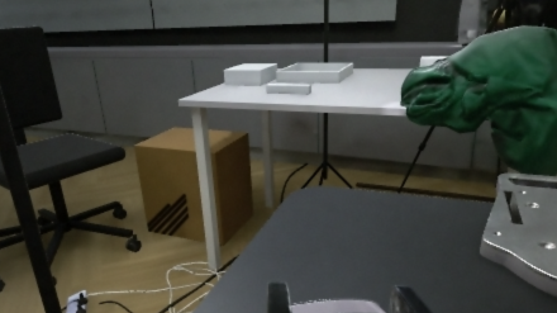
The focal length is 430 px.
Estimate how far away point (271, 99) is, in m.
1.45
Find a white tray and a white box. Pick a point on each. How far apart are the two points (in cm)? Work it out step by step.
White tray: pixel (328, 69), depth ≈ 192.7 cm
White box: pixel (261, 74), depth ≈ 169.7 cm
Offset in the image plane ≈ 30.8 cm
Depth offset = 192.7 - 169.7 = 23.0 cm
Total distance = sqrt(offset in the image plane^2 + depth offset^2) = sqrt(30.8^2 + 23.0^2) = 38.4 cm
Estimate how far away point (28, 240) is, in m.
0.66
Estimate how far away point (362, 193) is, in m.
0.64
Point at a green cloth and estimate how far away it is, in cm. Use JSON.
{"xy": [493, 66], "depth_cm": 114.8}
